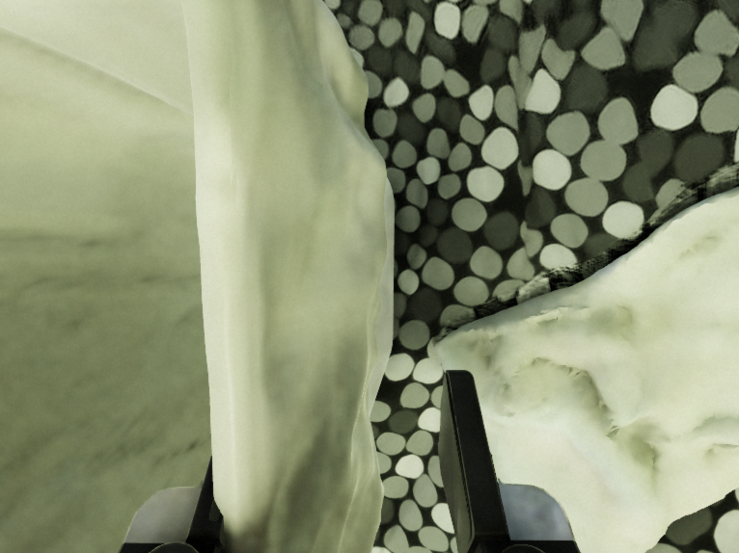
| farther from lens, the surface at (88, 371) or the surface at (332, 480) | The surface at (88, 371) |
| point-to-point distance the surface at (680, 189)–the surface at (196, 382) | 38.9 cm |
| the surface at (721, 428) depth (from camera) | 29.4 cm |
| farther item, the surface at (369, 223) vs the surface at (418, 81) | The surface at (418, 81) |
